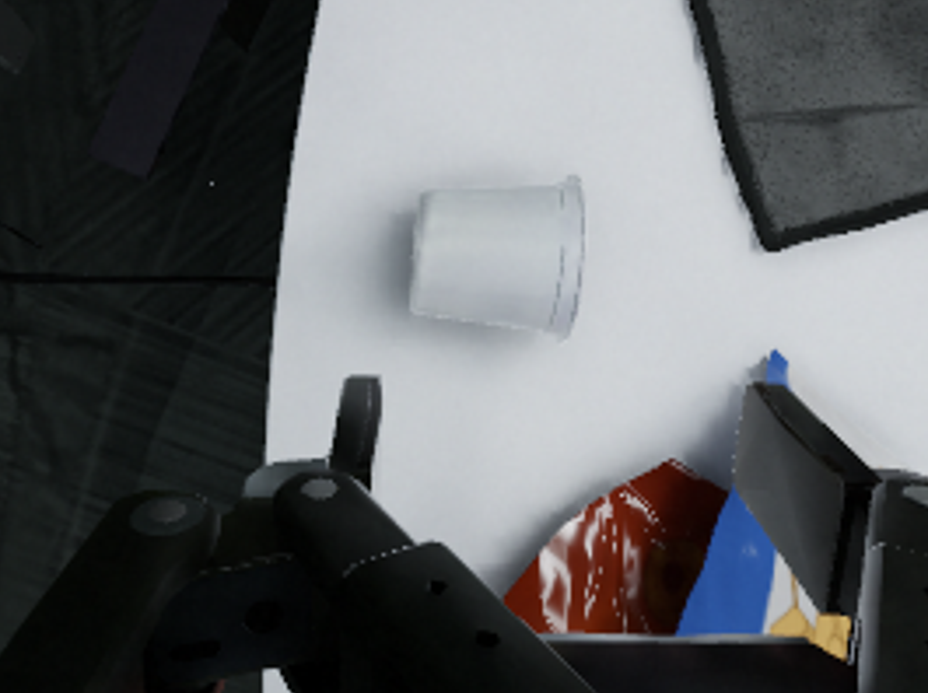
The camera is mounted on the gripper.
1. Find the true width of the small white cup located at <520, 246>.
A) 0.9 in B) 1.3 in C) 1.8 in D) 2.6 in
C
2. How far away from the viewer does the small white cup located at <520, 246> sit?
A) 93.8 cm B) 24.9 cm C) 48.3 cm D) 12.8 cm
B
